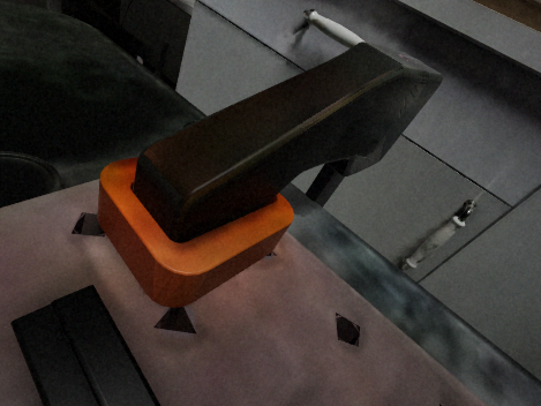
What's the range from the camera to the flat black strip seen at (124, 380)? Roughly is fine.
=> 4 centimeters
farther from camera: the point at (299, 272) or the point at (465, 343)?
=> the point at (465, 343)
Is the point at (380, 92) or the point at (464, 54) the nearer one?
=> the point at (380, 92)
depth of the point at (533, 194)
Roughly is fine.
=> 36 centimeters
What's the camera's distance to the point at (533, 365)? Roughly is fine.
=> 43 centimeters
Find the depth of the point at (345, 201). Roughly is fine.
=> 50 centimeters
What is the distance between the point at (533, 194) and the flat black strip seen at (124, 380), measured point to point? Roughly is fine.
=> 47 centimeters
